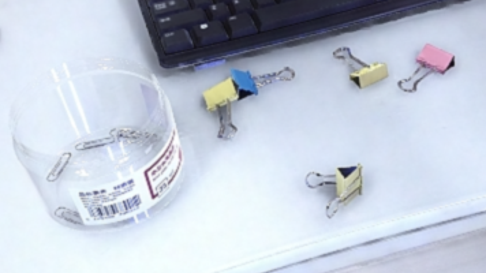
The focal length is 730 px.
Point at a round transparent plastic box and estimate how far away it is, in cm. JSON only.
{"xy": [144, 161], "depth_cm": 44.5}
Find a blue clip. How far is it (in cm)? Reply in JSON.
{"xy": [243, 89], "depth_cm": 54.6}
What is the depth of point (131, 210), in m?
0.46
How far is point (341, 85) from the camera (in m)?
0.56
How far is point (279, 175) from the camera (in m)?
0.50
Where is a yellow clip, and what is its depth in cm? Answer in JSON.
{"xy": [373, 77], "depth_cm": 55.0}
